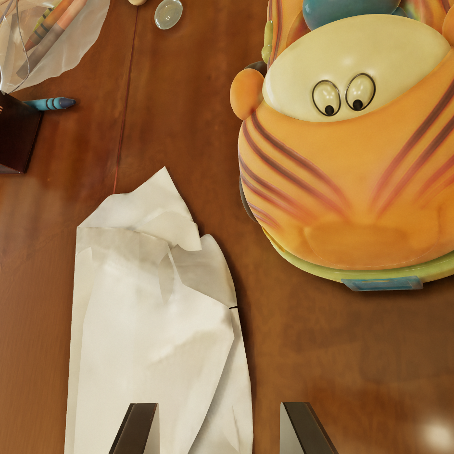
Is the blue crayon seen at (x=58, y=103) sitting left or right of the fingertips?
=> Left
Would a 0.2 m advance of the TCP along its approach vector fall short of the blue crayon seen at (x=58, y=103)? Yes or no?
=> No
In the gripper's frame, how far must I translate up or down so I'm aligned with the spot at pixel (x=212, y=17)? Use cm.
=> Up 17.3 cm
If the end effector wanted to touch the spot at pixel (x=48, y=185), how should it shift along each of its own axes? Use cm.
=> Left 10.8 cm, then up 8.3 cm, then forward 16.4 cm
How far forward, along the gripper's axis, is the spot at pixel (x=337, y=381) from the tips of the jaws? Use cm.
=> About 4.0 cm
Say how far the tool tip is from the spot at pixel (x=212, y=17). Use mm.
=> About 213 mm
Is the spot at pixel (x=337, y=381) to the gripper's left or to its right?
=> Right
